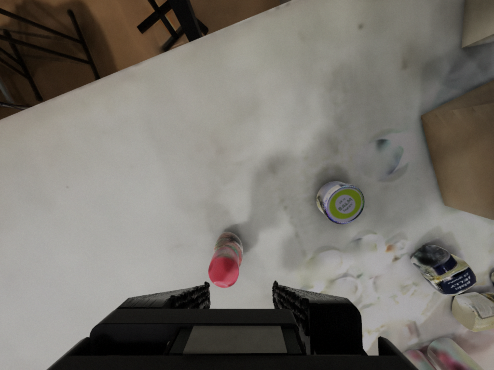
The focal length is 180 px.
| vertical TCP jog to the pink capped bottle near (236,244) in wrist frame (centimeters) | up: 2.7 |
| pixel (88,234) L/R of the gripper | left |
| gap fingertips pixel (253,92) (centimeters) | 18.2 |
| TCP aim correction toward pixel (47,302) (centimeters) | left: 24.6 and down: 5.7 |
